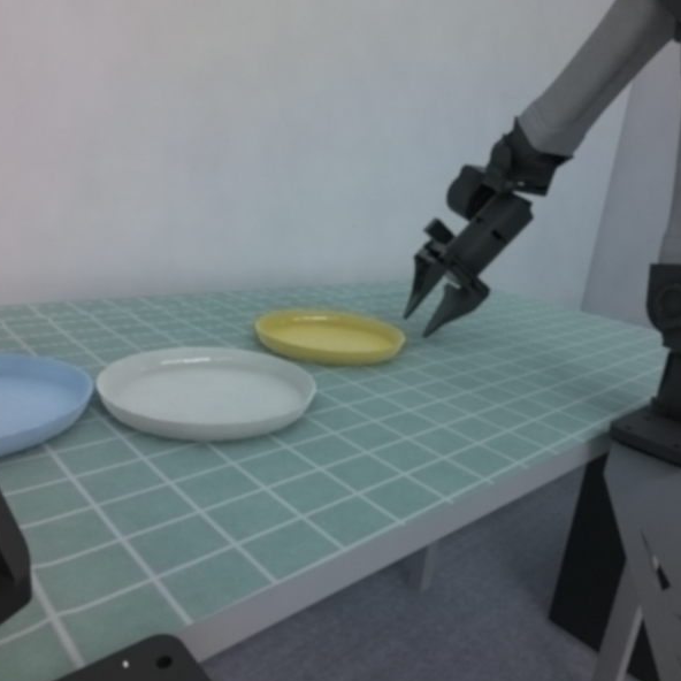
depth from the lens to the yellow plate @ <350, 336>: 743 mm.
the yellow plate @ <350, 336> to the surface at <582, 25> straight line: 1169 mm.
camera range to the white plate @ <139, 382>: 523 mm.
